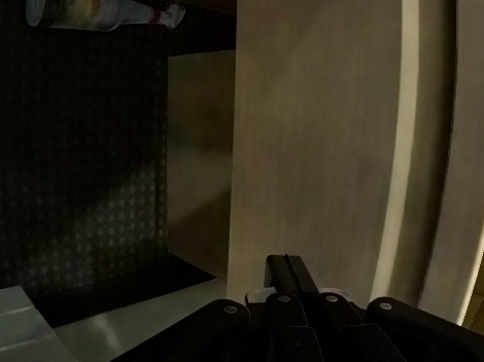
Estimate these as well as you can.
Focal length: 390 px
Q1. sideways move needed to align with the spot at pixel (351, 35), in cm? Number only. Use signs: + is right.
A1. 2.8

Q2. how far in front of the tool tip is the spot at pixel (351, 35), along the approach
Measure in cm. Number only.
A2. 1.3

Q3. In the wrist-mounted camera's picture, how far above or below the tool's aim does the spot at pixel (351, 35) appear, in cm? Number only. Positive means down.
A3. -10.4

